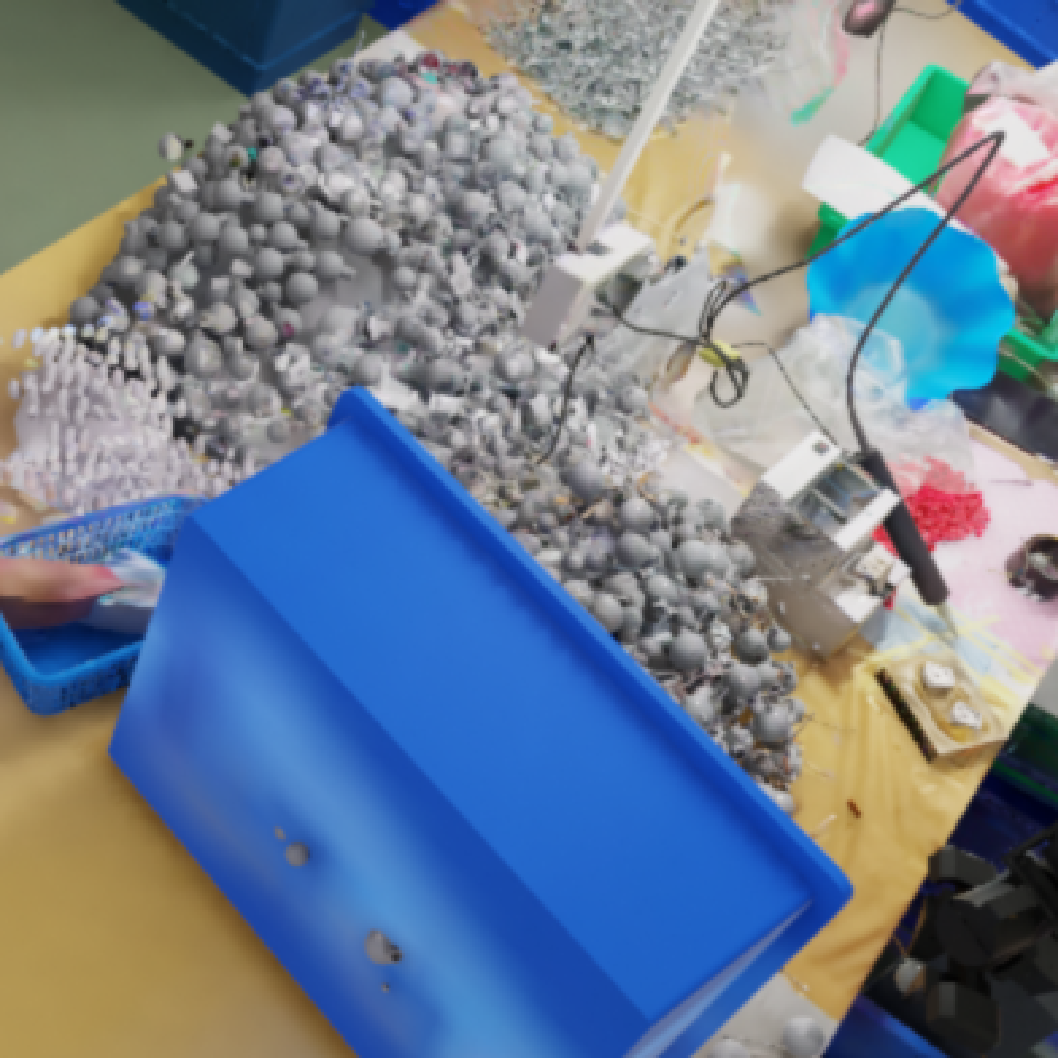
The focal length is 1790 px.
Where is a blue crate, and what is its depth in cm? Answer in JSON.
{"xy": [460, 784], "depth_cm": 127.1}
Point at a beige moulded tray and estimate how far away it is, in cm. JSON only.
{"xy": [935, 727], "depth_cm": 191.7}
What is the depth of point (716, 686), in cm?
173.3
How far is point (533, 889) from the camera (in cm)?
123.4
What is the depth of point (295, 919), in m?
1.50
